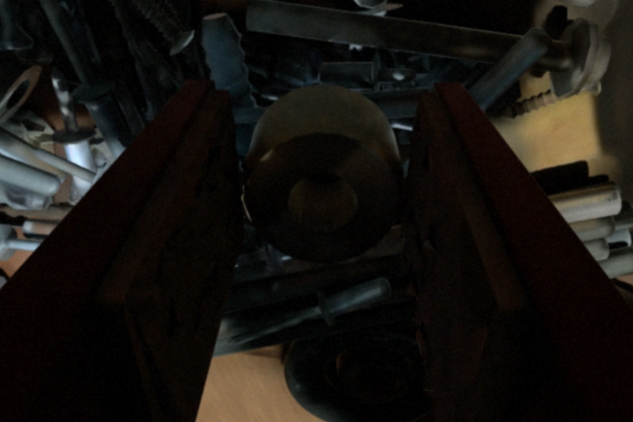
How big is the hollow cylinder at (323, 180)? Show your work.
True size ≈ 2.5 cm
Edges: (301, 260), (350, 90)
Size in the image = sqrt((350 - 301)^2 + (260 - 90)^2) = 177 px
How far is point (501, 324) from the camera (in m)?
0.032
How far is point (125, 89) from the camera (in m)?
0.095
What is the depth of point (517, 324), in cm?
3.2
